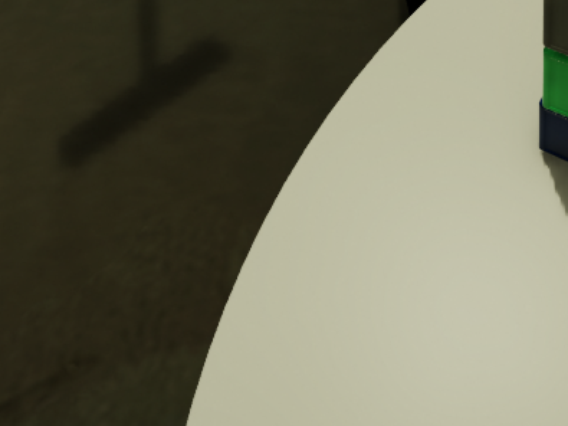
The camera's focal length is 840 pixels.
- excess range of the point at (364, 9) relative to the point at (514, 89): 0.92 m
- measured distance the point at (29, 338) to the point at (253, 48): 0.59 m
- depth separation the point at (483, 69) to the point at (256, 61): 0.93 m
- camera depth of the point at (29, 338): 1.32 m
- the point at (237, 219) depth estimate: 1.30 m
